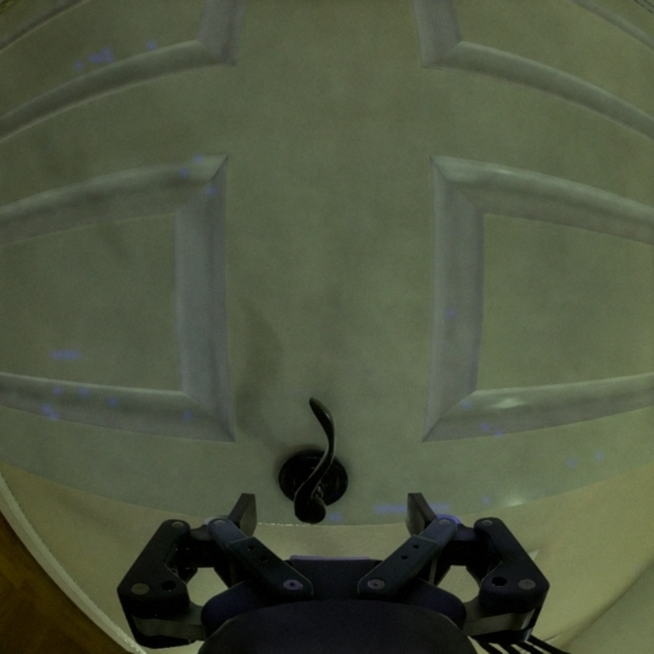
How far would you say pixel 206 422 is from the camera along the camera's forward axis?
292 millimetres

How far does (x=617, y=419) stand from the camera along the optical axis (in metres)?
0.287

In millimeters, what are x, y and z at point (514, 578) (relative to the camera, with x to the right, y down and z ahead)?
(62, 83, 75)

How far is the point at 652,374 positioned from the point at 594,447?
13.2 centimetres

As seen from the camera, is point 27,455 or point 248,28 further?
point 27,455

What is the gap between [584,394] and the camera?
0.291m

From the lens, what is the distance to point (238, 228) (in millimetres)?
258

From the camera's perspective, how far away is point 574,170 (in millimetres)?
247

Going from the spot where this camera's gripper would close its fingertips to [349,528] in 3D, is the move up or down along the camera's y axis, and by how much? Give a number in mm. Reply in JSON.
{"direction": "down", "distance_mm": 215}

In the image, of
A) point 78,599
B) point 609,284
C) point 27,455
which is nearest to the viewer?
point 609,284

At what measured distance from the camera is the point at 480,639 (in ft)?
0.228

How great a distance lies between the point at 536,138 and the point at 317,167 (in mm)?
218

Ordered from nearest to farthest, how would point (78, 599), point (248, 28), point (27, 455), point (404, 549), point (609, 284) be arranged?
1. point (404, 549)
2. point (248, 28)
3. point (609, 284)
4. point (27, 455)
5. point (78, 599)

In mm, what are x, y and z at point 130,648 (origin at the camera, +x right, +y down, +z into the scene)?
(-858, 1405, 774)

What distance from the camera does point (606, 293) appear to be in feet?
0.871

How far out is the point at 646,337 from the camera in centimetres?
27.3

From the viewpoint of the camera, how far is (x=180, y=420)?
292 mm

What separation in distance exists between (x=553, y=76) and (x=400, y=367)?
37.0 centimetres

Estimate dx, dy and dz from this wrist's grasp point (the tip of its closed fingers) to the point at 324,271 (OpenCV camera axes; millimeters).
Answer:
(-4, -149, 83)

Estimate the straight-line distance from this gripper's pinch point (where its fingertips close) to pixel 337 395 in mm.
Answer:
108

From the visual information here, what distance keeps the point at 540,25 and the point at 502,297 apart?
34.9 cm

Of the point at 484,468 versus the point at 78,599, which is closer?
the point at 484,468

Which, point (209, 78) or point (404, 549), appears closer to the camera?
point (404, 549)

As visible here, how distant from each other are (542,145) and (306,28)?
0.255 m

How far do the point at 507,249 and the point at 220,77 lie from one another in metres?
0.305

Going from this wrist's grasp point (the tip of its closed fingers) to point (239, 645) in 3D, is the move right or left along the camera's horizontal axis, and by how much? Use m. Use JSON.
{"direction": "left", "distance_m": 0.020}

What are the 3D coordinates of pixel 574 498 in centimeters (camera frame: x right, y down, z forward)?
(49.0, 34.0, 46.9)
